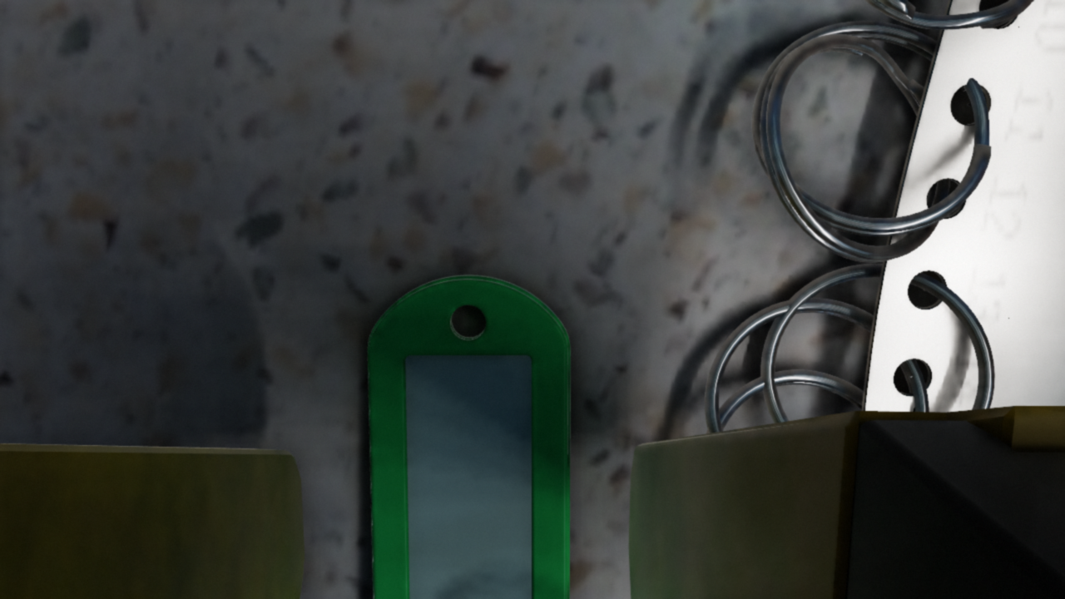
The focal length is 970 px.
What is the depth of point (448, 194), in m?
0.103
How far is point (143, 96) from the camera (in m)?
0.101
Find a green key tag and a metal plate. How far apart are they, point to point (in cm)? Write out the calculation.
Green key tag: pixel (440, 492), depth ≈ 10.5 cm
Metal plate: pixel (979, 245), depth ≈ 9.8 cm
Offset across the image ≈ 6.1 cm
Depth offset = 10.5 - 9.8 = 0.7 cm
Straight-line distance = √(offset across the image² + depth offset²) = √(6.1² + 0.7²) = 6.1 cm
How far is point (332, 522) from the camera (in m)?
0.111
